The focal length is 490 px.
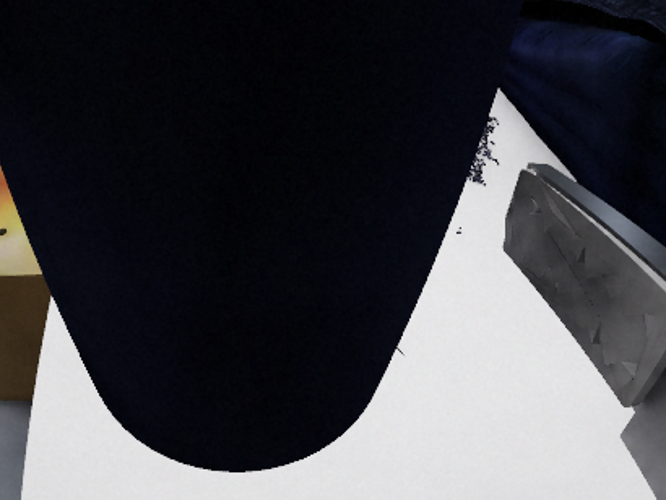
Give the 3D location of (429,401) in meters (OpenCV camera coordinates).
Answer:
(0.053, 0.080, 0.248)

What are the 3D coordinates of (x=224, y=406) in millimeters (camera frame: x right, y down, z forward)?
(-12, 18, 54)

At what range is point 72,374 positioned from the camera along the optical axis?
22.4 cm

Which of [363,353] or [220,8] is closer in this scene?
[220,8]

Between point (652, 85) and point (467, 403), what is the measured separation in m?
0.266

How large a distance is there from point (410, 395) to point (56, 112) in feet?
0.805

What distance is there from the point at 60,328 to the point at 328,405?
23.5 cm

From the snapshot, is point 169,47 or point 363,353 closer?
point 169,47

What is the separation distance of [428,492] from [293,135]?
228 mm

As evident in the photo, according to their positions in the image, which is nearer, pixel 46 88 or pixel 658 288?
pixel 46 88

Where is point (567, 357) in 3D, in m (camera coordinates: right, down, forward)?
(0.149, 0.066, 0.279)

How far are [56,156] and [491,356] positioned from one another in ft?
0.908

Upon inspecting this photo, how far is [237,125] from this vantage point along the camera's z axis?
27 millimetres

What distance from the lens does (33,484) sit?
0.180 metres

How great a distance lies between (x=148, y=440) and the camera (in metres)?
0.070

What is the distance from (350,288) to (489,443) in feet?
0.758

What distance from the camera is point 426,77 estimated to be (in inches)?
1.16

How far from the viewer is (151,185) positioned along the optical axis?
0.098 ft

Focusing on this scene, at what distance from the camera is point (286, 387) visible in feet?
0.173

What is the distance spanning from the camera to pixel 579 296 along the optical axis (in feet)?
0.199

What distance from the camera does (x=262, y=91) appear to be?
0.085ft
